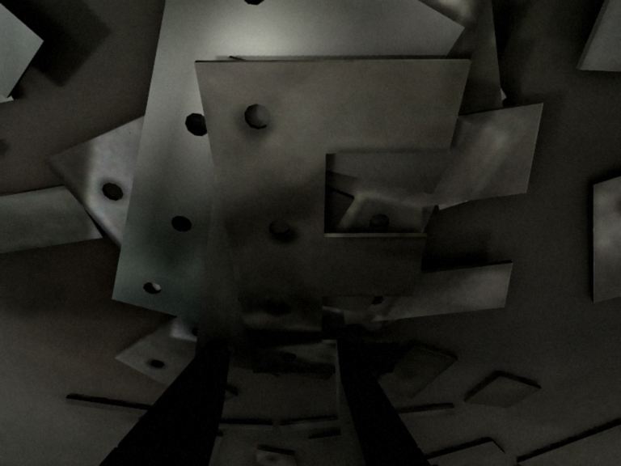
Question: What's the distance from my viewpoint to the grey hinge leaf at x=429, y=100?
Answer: 7.0 centimeters

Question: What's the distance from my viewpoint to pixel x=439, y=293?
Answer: 11.1 centimeters

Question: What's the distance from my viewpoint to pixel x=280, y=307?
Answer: 10.9 centimeters

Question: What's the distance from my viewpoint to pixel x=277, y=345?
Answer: 12.0 centimeters

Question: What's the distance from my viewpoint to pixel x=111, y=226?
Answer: 9.9 centimeters

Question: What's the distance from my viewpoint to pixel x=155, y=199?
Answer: 8.9 centimeters

